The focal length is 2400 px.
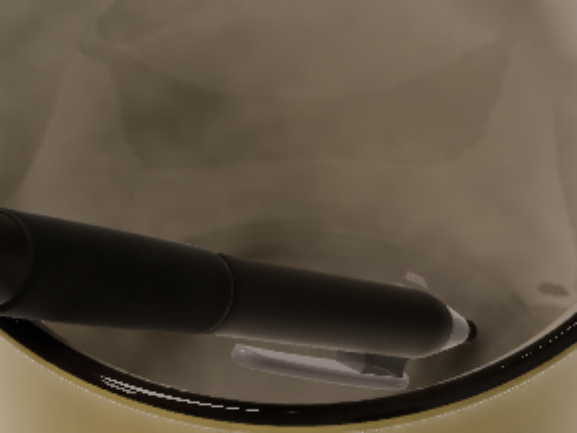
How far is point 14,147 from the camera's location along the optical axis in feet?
1.048

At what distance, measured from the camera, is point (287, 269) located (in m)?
0.310

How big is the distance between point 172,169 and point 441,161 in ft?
0.130

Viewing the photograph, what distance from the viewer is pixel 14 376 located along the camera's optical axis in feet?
0.943

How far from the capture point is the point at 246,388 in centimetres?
35.7

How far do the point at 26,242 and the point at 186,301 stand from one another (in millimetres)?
32

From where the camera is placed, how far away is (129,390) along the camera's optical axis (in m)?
0.262

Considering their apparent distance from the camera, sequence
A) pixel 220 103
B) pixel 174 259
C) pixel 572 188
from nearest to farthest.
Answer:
pixel 174 259, pixel 572 188, pixel 220 103

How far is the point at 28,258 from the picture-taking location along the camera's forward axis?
0.847 ft

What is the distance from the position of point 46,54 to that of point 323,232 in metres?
0.069

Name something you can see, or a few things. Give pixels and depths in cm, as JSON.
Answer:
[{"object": "black pen", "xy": [36, 256], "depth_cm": 25.8}]

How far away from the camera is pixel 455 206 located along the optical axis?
35.7 centimetres

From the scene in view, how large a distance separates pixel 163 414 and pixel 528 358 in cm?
4.1

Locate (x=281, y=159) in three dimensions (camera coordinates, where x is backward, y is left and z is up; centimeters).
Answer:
(-36.0, 0.1, 0.9)

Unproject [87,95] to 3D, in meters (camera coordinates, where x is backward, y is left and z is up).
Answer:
(-0.331, 0.028, 0.017)

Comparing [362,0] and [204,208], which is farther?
[204,208]

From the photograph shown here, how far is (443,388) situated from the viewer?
26.1 cm

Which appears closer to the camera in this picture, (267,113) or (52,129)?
(52,129)
